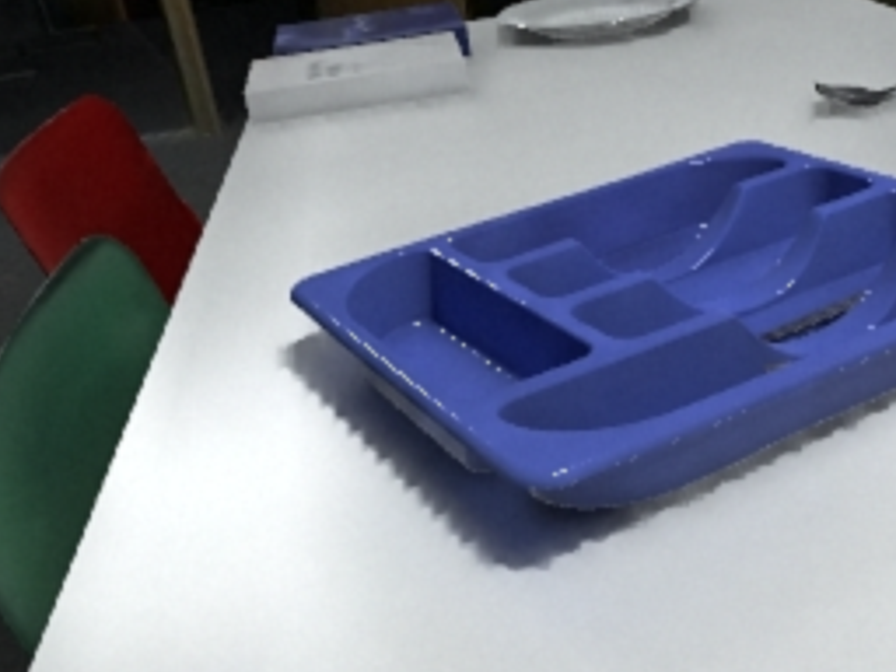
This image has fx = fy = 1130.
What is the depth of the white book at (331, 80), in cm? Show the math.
Actual size ≈ 23.2 cm
Opposite edges: (245, 94), (464, 60)
Size in pixels = √((464 − 245)² + (94 − 60)²) = 222 px
Depth = focal length × actual size ÷ size in pixels = 1130 × 23.2 ÷ 222 = 118.1 cm
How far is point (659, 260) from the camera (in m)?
0.717
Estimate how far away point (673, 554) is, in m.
0.449
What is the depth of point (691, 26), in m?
1.360
